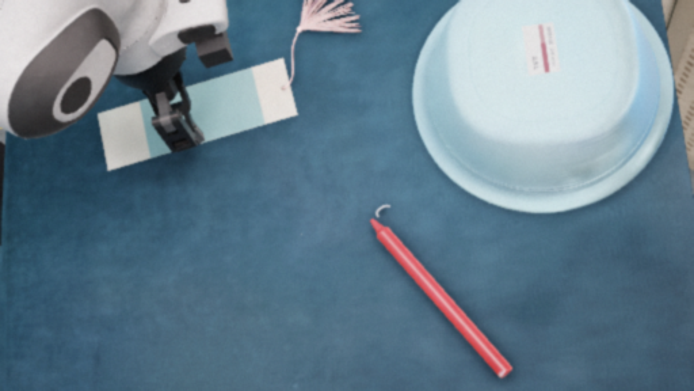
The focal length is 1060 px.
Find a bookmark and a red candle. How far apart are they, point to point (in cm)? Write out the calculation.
Bookmark: pixel (254, 90), depth ≈ 109.7 cm
Red candle: pixel (434, 295), depth ≈ 99.3 cm
Difference across the image ≈ 26.9 cm
Depth difference = 109.7 − 99.3 = 10.4 cm
Straight-line distance = √(difference across the image² + depth difference²) = √(26.9² + 10.4²) = 28.8 cm
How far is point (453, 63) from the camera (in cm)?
97.9
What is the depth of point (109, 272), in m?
1.065
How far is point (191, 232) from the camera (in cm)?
106.4
